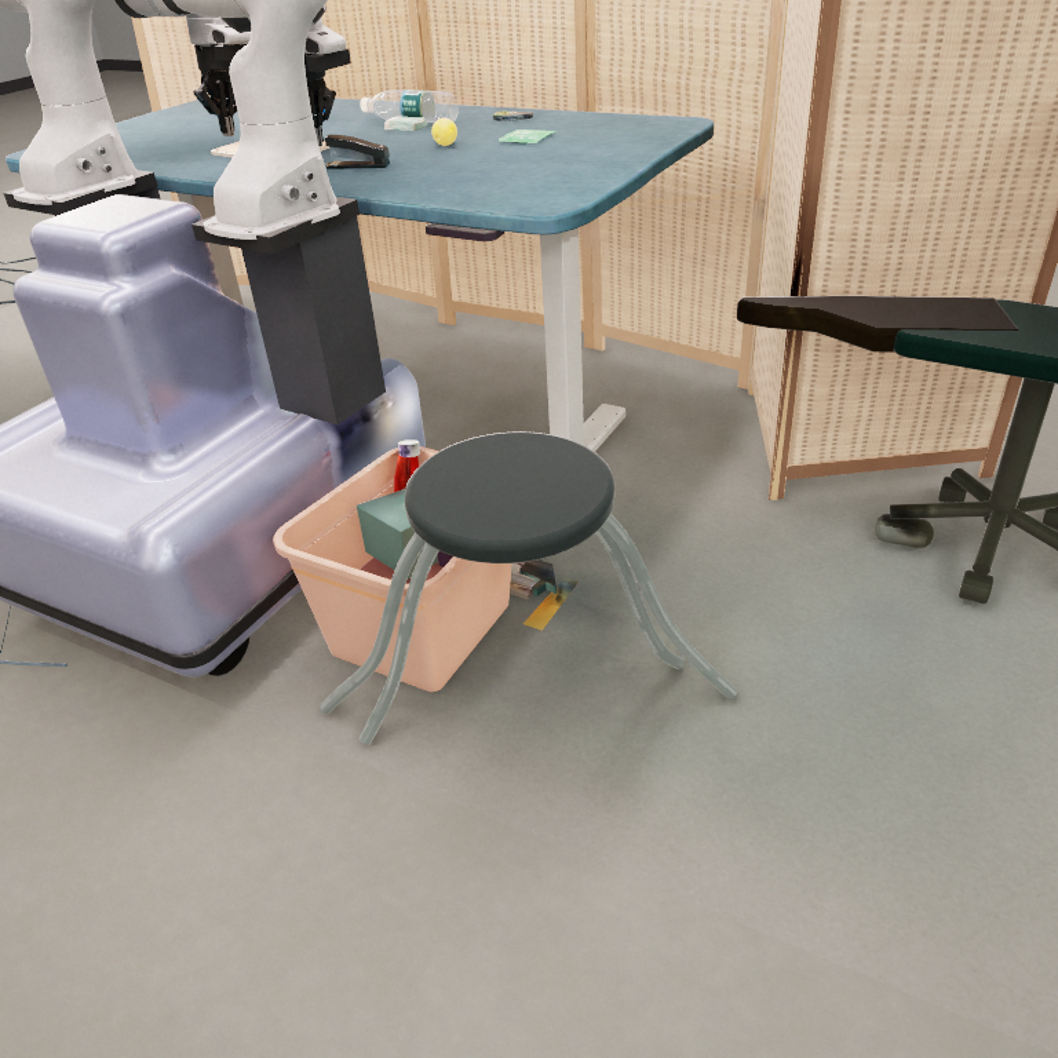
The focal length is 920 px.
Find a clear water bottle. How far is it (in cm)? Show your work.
Pixel: (440, 106)
Edge pixels: (366, 103), (458, 107)
Size in the image = √((458 − 366)² + (107 − 103)²) = 92 px
Real size ≈ 21.8 cm
Depth = focal length × real size / size in the image = 920 × 21.8 / 92 = 218.0 cm
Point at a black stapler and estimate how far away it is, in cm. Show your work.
Pixel: (358, 152)
Edge pixels: (330, 152), (388, 152)
Size in the image = 388 − 330 = 58 px
Real size ≈ 11.5 cm
Depth = focal length × real size / size in the image = 920 × 11.5 / 58 = 182.4 cm
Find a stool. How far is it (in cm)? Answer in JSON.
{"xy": [486, 493], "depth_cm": 128.4}
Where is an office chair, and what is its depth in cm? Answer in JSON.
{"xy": [904, 327], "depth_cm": 162.2}
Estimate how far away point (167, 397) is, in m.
1.545
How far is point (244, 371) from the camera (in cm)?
168.8
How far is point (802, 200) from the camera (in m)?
1.667
